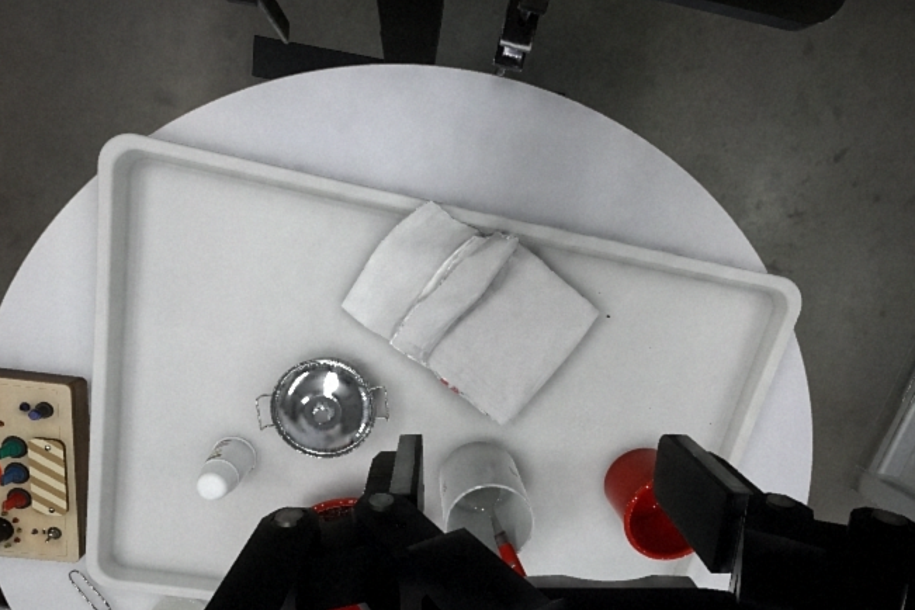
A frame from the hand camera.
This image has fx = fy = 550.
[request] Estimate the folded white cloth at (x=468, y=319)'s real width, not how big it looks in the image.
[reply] 14.4 centimeters.
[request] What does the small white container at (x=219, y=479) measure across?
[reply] 4.1 centimeters.
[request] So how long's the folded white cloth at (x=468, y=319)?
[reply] 20.4 centimeters.
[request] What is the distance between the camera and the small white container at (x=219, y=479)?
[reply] 49.4 centimeters.
